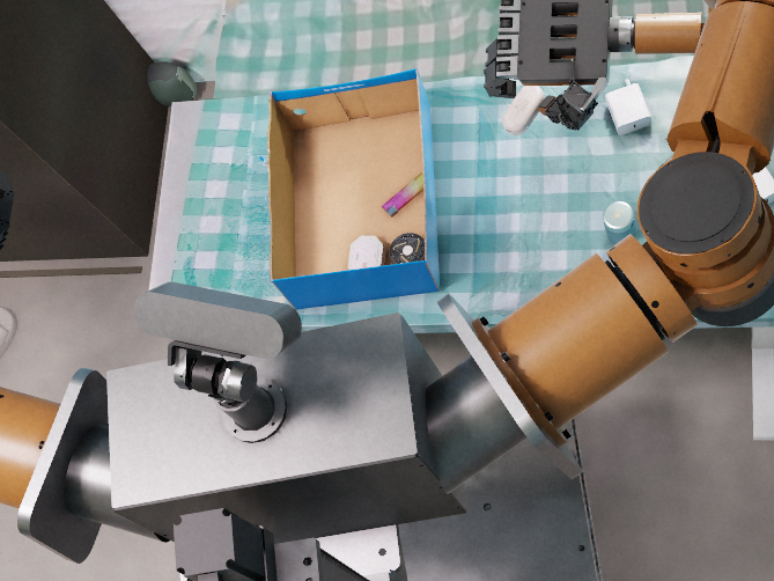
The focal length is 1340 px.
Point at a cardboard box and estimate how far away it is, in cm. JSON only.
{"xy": [323, 183], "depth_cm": 208.5}
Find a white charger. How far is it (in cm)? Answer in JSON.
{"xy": [628, 111], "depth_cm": 196.2}
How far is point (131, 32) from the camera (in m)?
2.87
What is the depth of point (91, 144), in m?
2.69
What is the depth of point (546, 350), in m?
1.40
